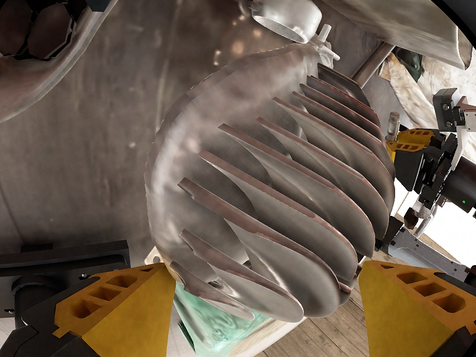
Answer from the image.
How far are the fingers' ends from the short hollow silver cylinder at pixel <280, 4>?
19.3 centimetres.
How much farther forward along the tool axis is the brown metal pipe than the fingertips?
28.5 centimetres.
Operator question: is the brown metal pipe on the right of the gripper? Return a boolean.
True
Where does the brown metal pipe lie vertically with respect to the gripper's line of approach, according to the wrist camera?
13.8 centimetres up.
